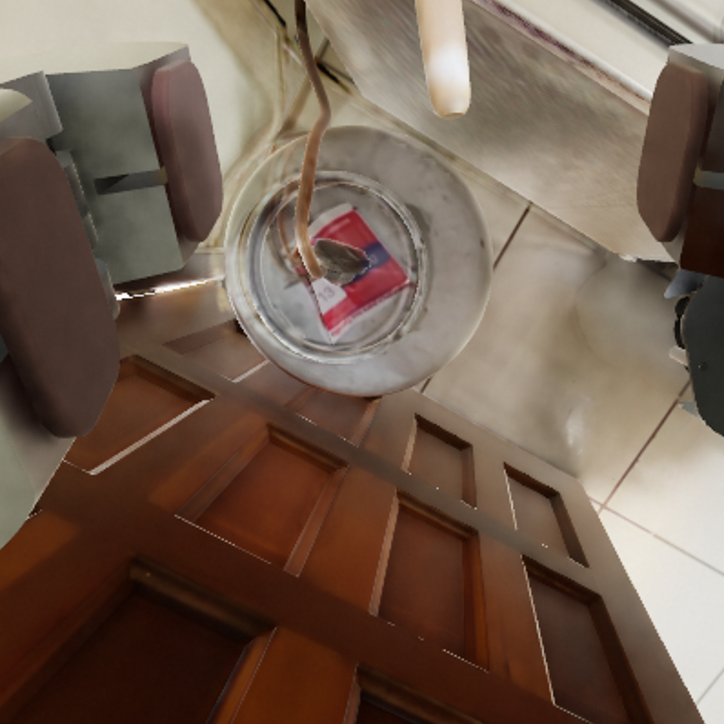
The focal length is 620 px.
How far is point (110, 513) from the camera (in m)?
0.433
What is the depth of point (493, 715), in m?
0.453
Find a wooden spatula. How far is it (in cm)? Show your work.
Pixel: (430, 15)
Edges: (420, 45), (465, 39)
Size in the image = sqrt((465 - 420)^2 + (45 - 39)^2) = 45 px
Physical size ≈ 2.0 cm
Distance from the camera = focal length * physical size / size in the image = 620 * 2.0 / 45 = 27.6 cm
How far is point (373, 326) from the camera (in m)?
0.753
